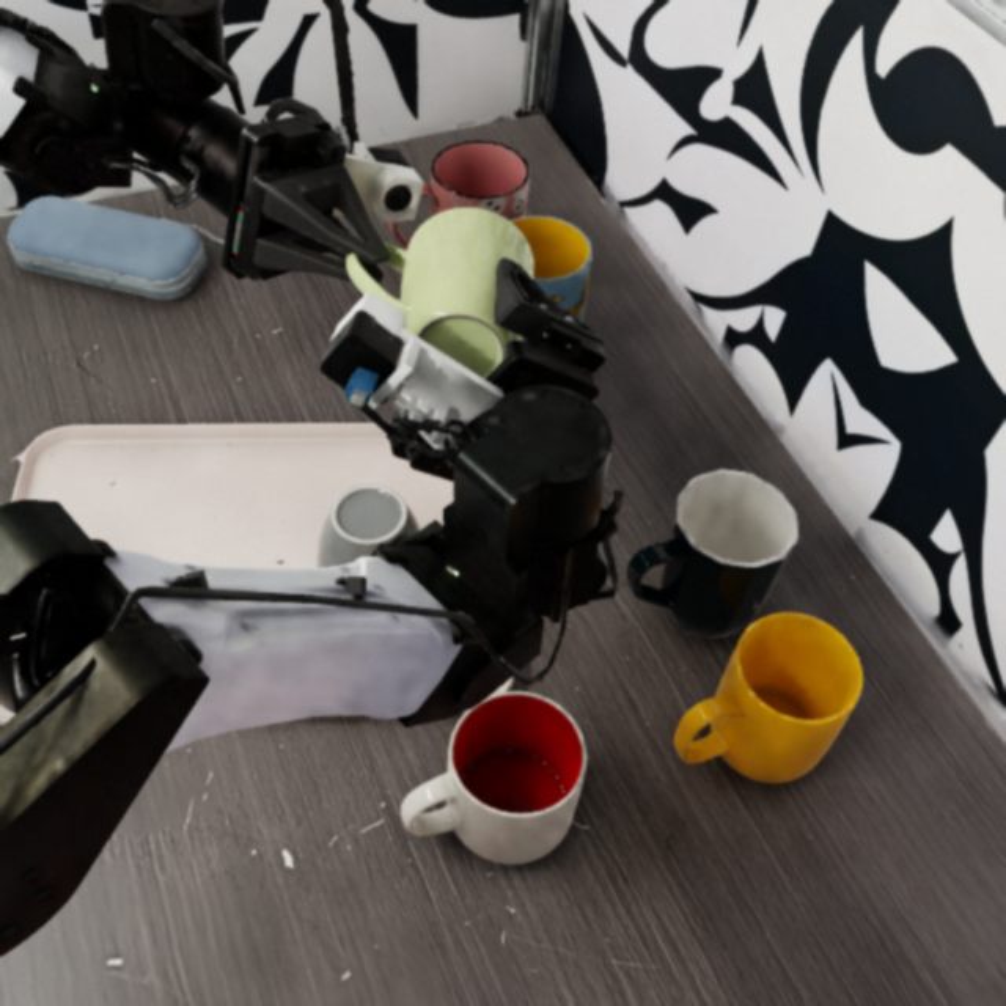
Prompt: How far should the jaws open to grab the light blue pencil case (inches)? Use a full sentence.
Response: A gripper closing on the light blue pencil case needs an opening of about 3.0 inches.

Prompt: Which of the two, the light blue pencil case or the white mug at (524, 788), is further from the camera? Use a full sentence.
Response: Of the light blue pencil case and the white mug at (524, 788), the one sitting further away is the light blue pencil case.

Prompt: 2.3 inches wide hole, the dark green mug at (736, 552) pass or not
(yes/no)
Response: No.

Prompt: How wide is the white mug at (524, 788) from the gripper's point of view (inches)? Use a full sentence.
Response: To fit around the white mug at (524, 788), the fingers should spread 3.3 inches.

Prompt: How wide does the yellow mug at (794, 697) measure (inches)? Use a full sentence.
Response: The yellow mug at (794, 697) is roughly 3.3 inches across.

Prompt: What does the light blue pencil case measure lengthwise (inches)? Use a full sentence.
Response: The estimate for the length of the light blue pencil case is 7.0 inches.

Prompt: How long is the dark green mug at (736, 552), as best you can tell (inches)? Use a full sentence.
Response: From one end to the other, the dark green mug at (736, 552) is roughly 4.9 inches.

